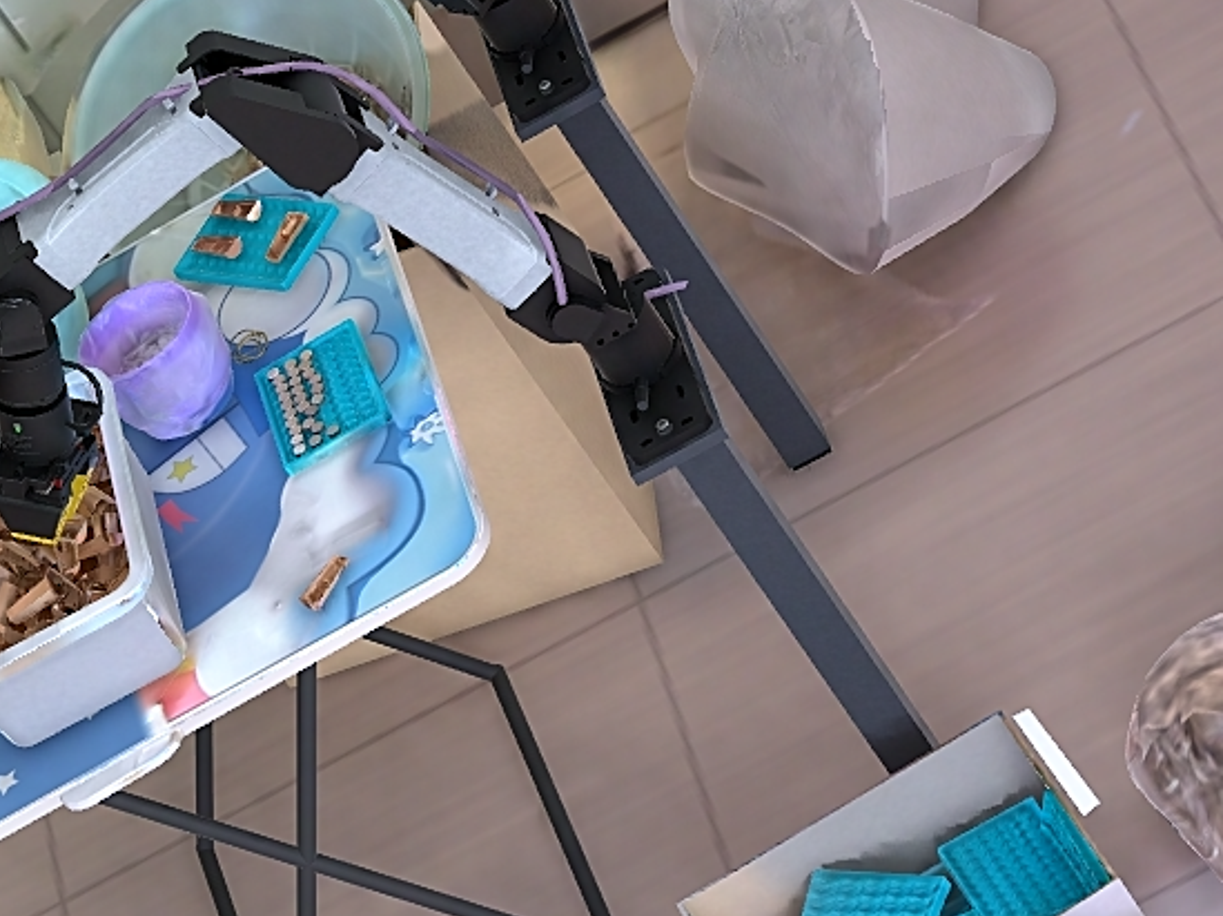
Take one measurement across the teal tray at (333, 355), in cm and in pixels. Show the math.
Actual span ≈ 9.7 cm
Opposite edges: (271, 425), (373, 367)
Span in the image = √((373 - 271)² + (425 - 367)²) = 117 px
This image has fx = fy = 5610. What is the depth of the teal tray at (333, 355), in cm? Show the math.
Depth = focal length × actual span / span in the image = 5610 × 9.7 / 117 = 465.1 cm
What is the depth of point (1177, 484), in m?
4.749
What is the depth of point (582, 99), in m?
4.621
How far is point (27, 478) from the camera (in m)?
4.260
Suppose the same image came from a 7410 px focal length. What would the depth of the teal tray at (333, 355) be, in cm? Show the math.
Depth = focal length × actual span / span in the image = 7410 × 9.7 / 117 = 614.3 cm
